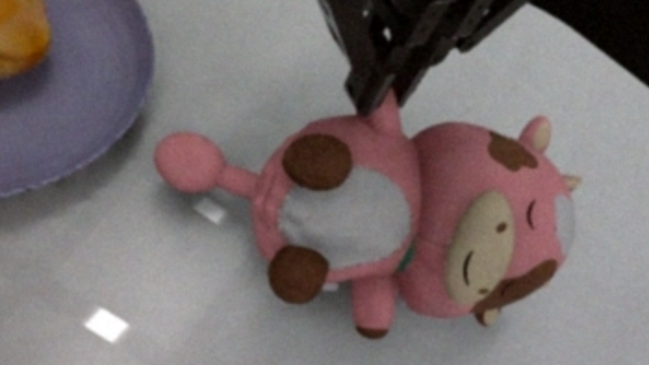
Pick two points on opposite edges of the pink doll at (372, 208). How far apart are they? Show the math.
Actual span ≈ 12.8 cm
Edge pixels: (361, 114), (387, 333)
Span in pixels = √((387 − 361)² + (333 − 114)²) = 221 px
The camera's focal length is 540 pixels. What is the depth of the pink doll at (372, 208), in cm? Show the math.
Depth = focal length × actual span / span in pixels = 540 × 12.8 / 221 = 31.3 cm
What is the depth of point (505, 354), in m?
0.387
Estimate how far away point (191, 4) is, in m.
0.399
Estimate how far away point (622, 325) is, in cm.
44.3
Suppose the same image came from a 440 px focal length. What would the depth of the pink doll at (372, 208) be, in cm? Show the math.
Depth = focal length × actual span / span in pixels = 440 × 12.8 / 221 = 25.5 cm
